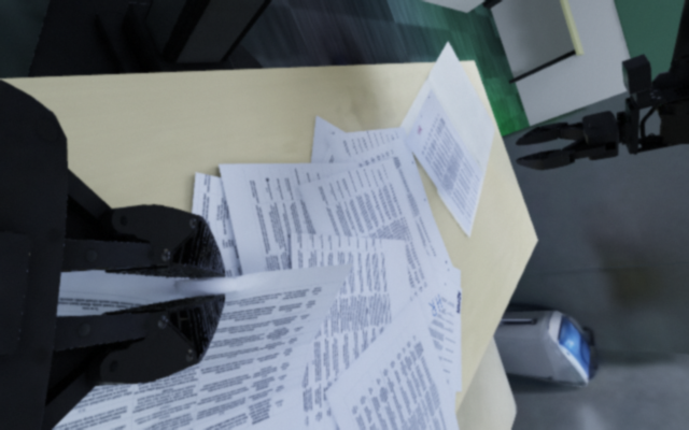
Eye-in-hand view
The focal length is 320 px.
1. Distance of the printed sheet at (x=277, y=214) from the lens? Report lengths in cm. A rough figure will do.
35 cm.
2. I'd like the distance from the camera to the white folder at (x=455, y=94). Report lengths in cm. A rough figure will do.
79 cm.
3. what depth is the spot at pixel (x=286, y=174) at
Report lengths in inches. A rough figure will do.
15 in.
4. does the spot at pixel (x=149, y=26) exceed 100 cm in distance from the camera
No.
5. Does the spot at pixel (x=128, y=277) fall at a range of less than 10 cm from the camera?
No.
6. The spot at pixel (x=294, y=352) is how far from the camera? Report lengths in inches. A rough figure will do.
12 in.
